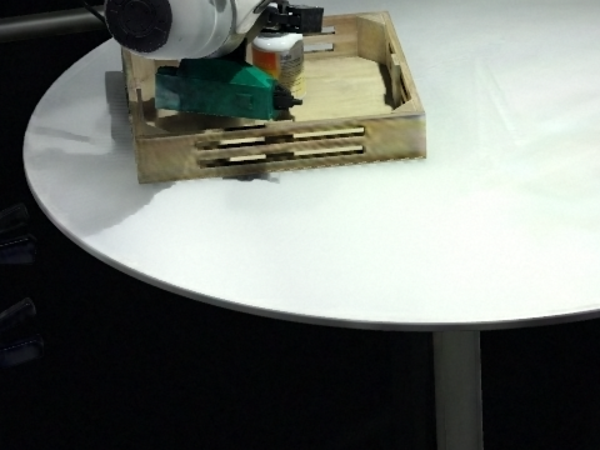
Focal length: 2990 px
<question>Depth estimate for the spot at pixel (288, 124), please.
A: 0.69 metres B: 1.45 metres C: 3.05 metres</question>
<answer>C</answer>
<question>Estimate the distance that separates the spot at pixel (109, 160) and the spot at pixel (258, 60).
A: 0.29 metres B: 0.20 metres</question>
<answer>B</answer>
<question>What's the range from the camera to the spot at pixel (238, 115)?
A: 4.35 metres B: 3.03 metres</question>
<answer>B</answer>
